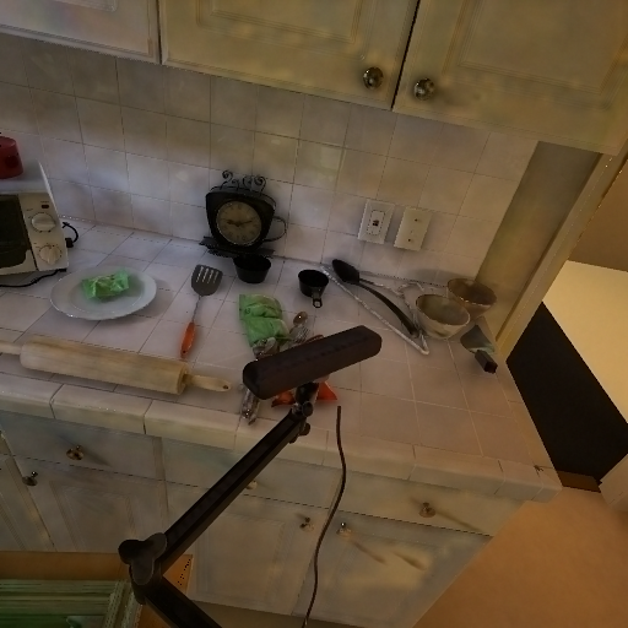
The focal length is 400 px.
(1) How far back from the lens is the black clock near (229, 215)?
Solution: I'd say 105.3 cm.
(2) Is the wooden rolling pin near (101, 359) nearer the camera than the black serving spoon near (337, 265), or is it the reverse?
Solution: The nearer one is the wooden rolling pin.
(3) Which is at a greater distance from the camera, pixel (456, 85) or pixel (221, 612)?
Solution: Pixel (221, 612), I'd say.
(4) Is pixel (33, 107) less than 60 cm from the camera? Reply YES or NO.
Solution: NO.
